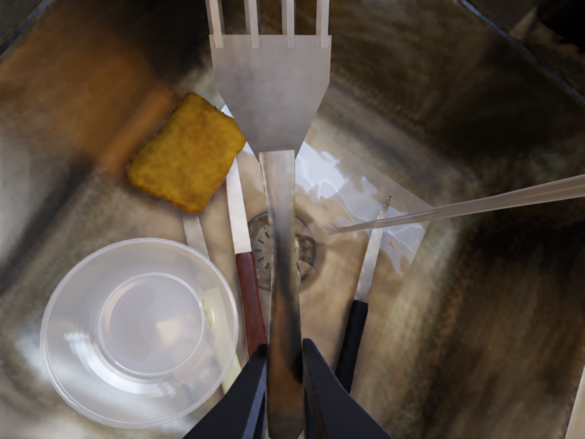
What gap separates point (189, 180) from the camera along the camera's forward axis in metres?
0.21

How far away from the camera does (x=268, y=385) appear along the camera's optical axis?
0.323ft

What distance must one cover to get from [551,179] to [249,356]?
277mm

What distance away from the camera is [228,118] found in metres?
0.23

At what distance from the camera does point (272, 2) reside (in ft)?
0.75

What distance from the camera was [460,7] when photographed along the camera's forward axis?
0.577ft

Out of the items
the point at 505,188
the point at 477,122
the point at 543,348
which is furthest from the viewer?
the point at 505,188

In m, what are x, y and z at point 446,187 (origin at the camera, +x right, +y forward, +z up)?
(0.157, 0.294, 0.033)

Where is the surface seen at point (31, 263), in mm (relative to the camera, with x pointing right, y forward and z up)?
(-172, 190, -29)

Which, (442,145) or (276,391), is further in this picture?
(442,145)

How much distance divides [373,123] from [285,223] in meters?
0.25

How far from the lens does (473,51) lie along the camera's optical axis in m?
0.19

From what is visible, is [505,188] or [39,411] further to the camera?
[505,188]

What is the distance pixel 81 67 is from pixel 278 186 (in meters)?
0.15

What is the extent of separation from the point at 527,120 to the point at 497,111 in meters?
0.02

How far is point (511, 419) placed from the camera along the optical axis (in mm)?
181

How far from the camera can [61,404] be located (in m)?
0.19
